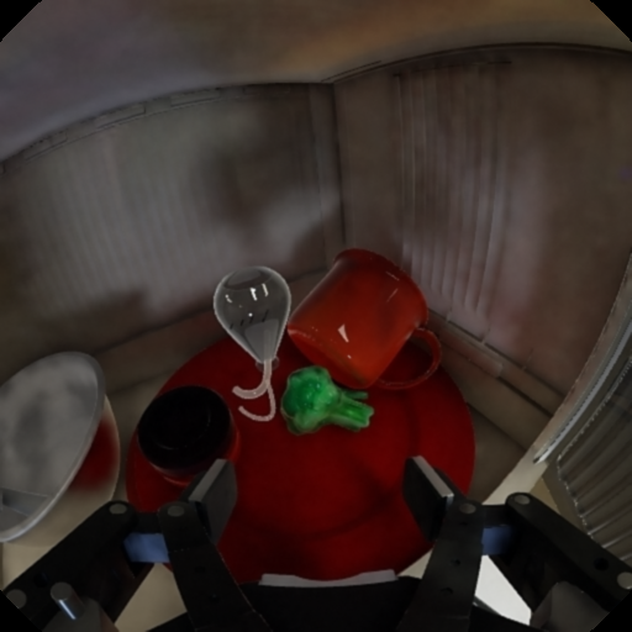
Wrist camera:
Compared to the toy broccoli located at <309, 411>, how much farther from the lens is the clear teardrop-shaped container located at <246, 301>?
2.8 cm
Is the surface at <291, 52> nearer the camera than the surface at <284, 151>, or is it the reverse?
the surface at <291, 52>
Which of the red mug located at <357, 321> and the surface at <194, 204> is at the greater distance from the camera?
the surface at <194, 204>
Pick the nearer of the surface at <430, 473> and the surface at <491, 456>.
the surface at <430, 473>
